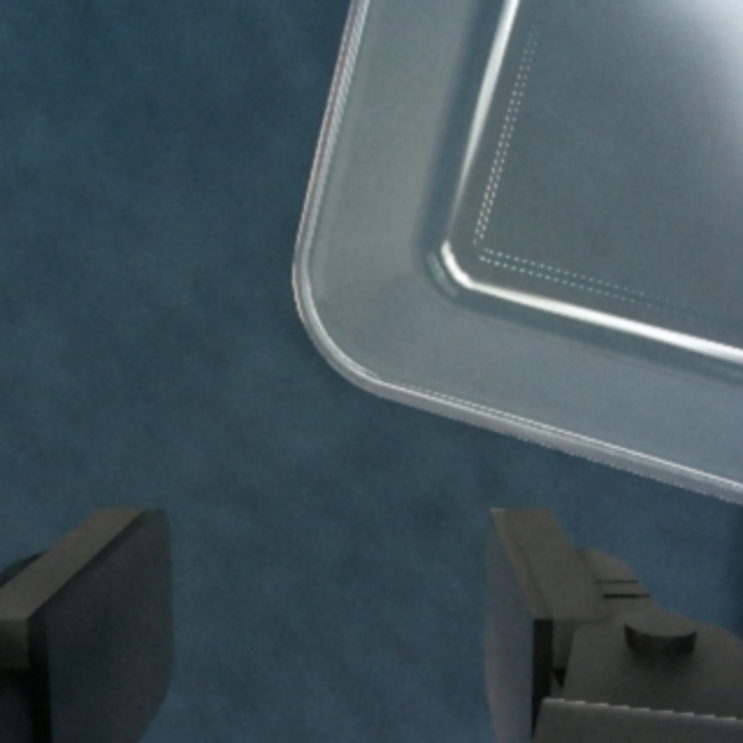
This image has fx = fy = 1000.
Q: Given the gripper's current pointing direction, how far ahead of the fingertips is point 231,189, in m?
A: 0.115 meters
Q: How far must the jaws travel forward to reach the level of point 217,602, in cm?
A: 11.8 centimeters
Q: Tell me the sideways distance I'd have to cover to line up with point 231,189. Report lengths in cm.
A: left: 2.9 centimeters
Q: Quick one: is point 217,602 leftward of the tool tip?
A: yes
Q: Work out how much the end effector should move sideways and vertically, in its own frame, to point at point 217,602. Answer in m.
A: left: 0.035 meters and down: 0.042 meters
